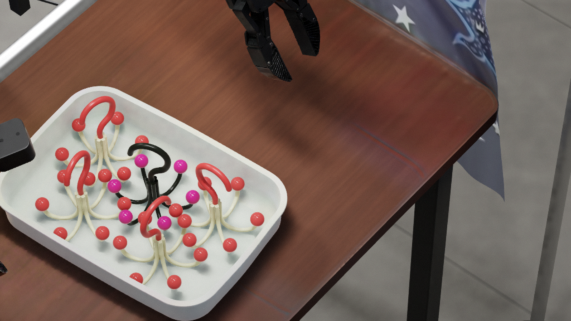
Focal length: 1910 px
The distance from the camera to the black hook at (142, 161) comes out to 2.62 m.
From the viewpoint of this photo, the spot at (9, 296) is 2.54 m away.
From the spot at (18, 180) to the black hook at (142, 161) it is 0.17 m.
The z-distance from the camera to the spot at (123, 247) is 2.54 m.
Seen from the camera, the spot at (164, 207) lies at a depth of 2.63 m.
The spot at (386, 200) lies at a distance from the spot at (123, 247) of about 0.37 m.
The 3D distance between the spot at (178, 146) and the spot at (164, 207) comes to 0.09 m.
